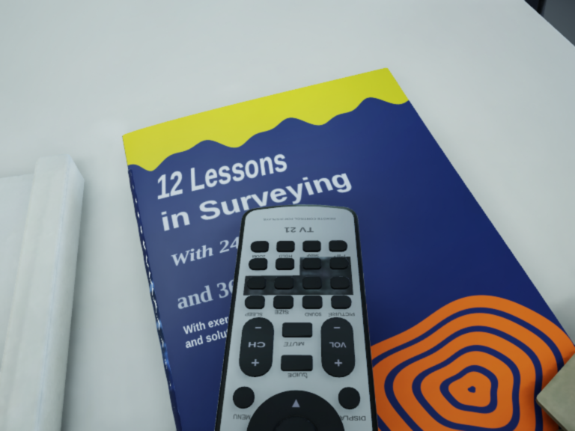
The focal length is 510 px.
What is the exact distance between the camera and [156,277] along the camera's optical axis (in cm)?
26.8

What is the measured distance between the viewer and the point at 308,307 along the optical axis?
0.18 metres

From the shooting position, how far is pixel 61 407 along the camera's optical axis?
275 mm

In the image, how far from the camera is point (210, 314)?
0.830 ft

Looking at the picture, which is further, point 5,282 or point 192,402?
point 5,282

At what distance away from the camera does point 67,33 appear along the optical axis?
18.30 inches

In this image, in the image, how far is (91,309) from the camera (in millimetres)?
308

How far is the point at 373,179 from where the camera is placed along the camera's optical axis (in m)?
0.30

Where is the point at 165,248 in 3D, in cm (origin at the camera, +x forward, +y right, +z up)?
(27.7, -6.6, -1.8)

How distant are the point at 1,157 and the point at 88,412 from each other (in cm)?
21.2

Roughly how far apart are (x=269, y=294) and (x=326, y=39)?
12.43 inches

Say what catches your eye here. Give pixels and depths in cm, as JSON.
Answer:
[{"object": "remote control", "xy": [280, 375], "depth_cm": 16.6}]

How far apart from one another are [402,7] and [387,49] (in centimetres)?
6.2

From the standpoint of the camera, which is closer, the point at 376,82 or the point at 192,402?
the point at 192,402

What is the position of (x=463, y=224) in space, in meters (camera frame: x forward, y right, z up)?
(0.277, 0.095, -0.005)

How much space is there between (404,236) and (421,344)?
0.196 feet

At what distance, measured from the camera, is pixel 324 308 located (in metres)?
0.18

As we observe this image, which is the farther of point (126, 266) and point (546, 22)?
point (546, 22)
